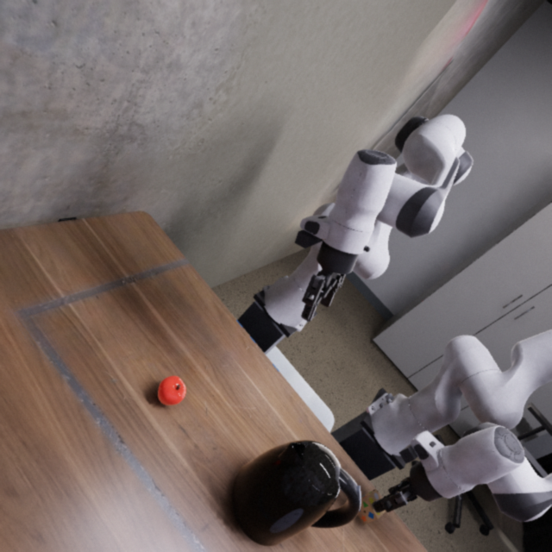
Q: How far into the scene is the spot at (97,179), counting from the camera? Answer in a sentence.
A: The camera is separated from the spot at (97,179) by 988 millimeters.
Q: Under 1000 millimeters from the camera, the black kettle at pixel (308,483)?
A: yes
Q: Give the depth of the spot at (140,284) relative to the camera. Answer in a sentence.
A: In this image, the depth of the spot at (140,284) is roughly 1015 millimeters.
Q: Camera distance of the spot at (147,197)? Answer in a sentence.
A: Measured from the camera, the spot at (147,197) is 1201 millimeters away.
Q: What's the depth to the spot at (420,400)? Answer in a sentence.
A: Measured from the camera, the spot at (420,400) is 1087 millimeters away.
